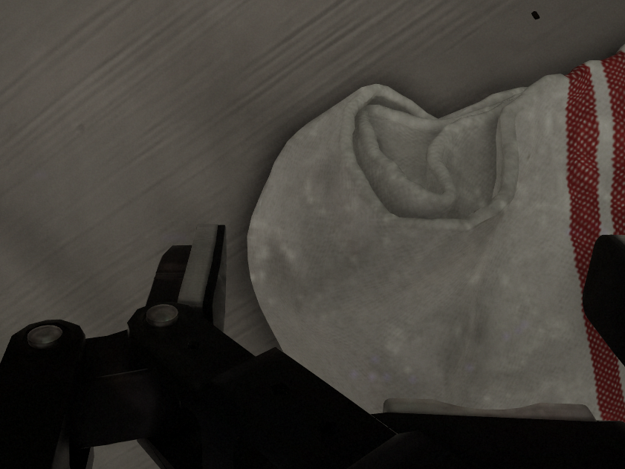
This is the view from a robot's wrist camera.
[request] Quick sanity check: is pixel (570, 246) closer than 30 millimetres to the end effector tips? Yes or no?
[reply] no
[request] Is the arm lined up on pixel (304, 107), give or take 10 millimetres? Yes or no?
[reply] no
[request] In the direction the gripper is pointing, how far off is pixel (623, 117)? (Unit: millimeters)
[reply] 37 millimetres
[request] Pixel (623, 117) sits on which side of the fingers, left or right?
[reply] right
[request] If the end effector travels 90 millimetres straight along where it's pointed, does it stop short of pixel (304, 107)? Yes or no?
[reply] no
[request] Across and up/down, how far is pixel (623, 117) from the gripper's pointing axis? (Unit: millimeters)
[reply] right: 71 millimetres; up: 23 millimetres
